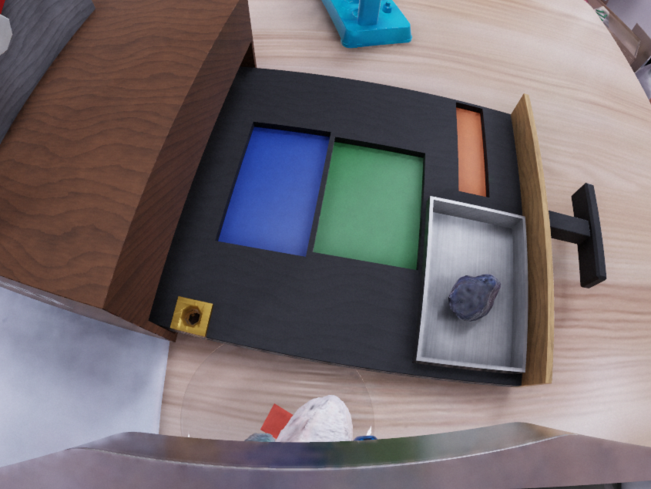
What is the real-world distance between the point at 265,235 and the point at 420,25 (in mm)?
236

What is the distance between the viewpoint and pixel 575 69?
285 millimetres

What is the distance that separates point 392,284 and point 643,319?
7.49 inches

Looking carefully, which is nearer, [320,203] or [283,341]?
[283,341]

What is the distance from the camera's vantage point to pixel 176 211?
6.30 inches

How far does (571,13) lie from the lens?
33.1cm

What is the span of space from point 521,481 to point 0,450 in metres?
0.27

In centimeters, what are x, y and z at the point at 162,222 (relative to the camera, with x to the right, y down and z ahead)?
(-6.7, -0.9, 14.8)

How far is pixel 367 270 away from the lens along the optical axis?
0.597 ft

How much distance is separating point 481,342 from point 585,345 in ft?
0.26

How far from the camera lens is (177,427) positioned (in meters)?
0.17

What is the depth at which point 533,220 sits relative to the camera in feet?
0.60

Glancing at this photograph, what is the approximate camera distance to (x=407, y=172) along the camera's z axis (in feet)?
0.69

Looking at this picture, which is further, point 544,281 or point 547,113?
point 547,113

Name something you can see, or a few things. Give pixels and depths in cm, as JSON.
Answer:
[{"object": "blue test tube rack", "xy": [356, 14], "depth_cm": 27.1}, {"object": "dark mineral", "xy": [471, 296], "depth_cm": 16.8}, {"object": "case", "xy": [112, 164], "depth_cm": 13.0}]

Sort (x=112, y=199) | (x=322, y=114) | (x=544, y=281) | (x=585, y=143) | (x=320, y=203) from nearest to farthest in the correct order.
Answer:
(x=112, y=199) < (x=544, y=281) < (x=320, y=203) < (x=322, y=114) < (x=585, y=143)

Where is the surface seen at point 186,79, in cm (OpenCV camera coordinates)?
(-6.0, -7.2, 14.8)

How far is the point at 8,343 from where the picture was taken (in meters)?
0.17
